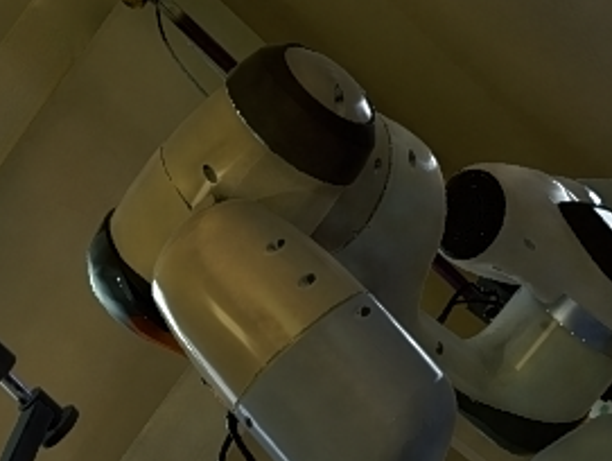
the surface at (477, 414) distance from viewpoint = 2.11 m
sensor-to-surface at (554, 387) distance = 2.10 m
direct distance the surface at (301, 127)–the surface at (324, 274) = 0.10 m
